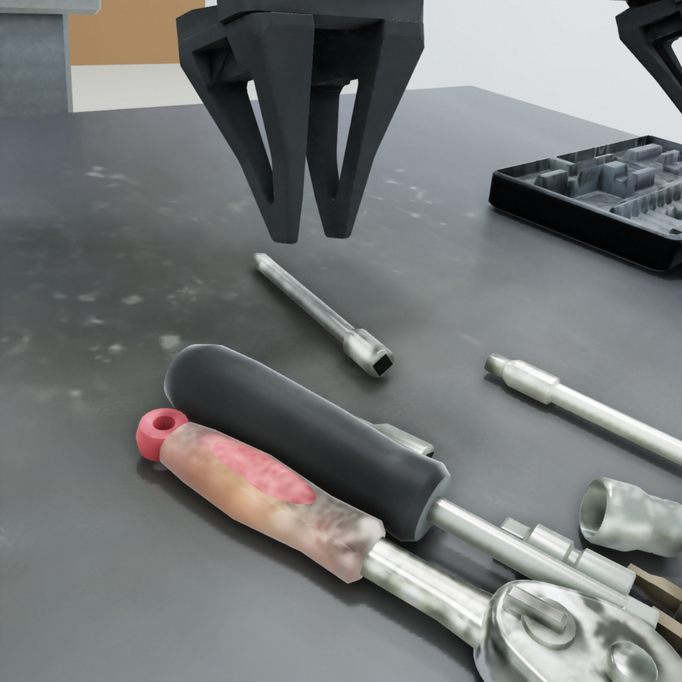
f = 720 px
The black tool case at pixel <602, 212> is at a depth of 0.384 metres.
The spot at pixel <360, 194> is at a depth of 0.272 metres.
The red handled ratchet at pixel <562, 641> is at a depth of 0.147 metres.
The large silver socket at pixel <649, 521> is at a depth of 0.186 metres.
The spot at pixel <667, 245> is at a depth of 0.365 metres.
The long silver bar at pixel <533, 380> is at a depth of 0.251 metres.
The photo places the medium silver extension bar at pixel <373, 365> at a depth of 0.249 metres.
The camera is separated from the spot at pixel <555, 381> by 0.249 metres.
